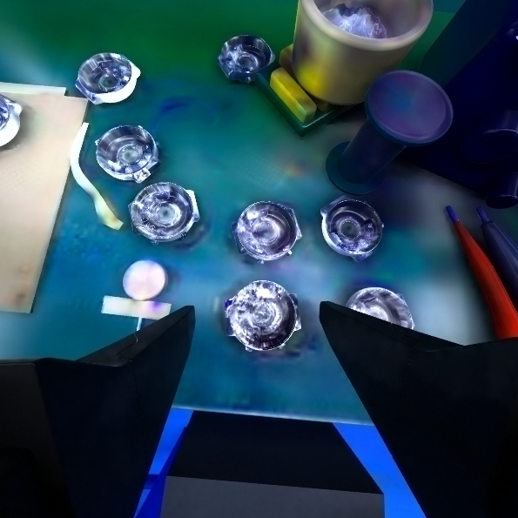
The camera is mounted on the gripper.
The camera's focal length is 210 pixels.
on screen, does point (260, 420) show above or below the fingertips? below
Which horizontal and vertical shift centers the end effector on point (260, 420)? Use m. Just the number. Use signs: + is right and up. [0.010, -0.148]
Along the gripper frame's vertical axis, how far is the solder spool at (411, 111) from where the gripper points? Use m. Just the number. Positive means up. 0.106
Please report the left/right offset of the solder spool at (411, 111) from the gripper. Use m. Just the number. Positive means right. 0.089
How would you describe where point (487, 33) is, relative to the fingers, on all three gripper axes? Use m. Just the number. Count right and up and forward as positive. [0.124, 0.143, 0.029]
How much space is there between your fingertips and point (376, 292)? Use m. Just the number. 0.099
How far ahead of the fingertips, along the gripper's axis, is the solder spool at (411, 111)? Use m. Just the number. 0.030
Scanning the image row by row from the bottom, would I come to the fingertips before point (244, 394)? no
